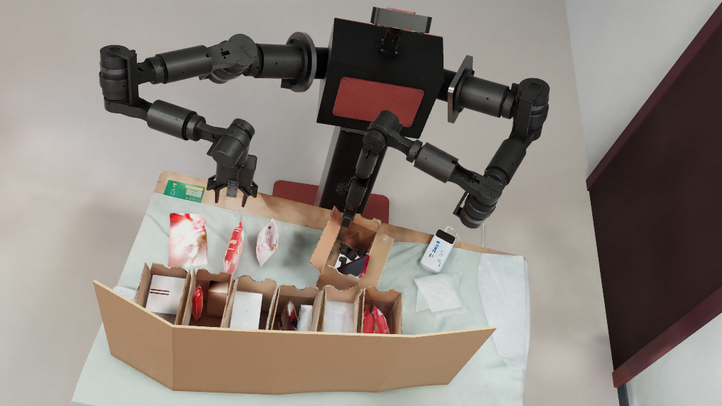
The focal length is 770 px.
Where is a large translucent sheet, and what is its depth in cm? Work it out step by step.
Location: (503, 302)
Edge pixels: (483, 307), (525, 307)
Size in the image = 525 - 483 = 42 px
Physical size ~ 13.6 cm
Distance = focal length * physical size / size in the image = 770 * 13.6 / 42 = 249.3 cm
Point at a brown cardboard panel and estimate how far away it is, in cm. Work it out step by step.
Location: (228, 359)
Edge pixels: (105, 332), (458, 372)
Size in the image = sqrt((458 - 105)**2 + (372 - 332)**2) = 355 px
Physical size ~ 93.2 cm
Distance = focal length * physical size / size in the image = 770 * 93.2 / 355 = 202.2 cm
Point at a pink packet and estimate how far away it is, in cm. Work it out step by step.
Location: (267, 245)
Edge pixels: (264, 262), (270, 220)
Size in the image = sqrt((270 - 264)**2 + (262 - 220)**2) = 42 px
Physical size ~ 12.8 cm
Distance = focal length * physical size / size in the image = 770 * 12.8 / 42 = 234.7 cm
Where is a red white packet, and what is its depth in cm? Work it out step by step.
Location: (182, 249)
Edge pixels: (169, 240), (207, 240)
Size in the image = 207 - 169 = 38 px
Physical size ~ 11.0 cm
Distance = focal length * physical size / size in the image = 770 * 11.0 / 38 = 222.9 cm
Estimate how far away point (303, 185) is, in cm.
308.0
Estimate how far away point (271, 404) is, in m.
2.088
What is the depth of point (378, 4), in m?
3.800
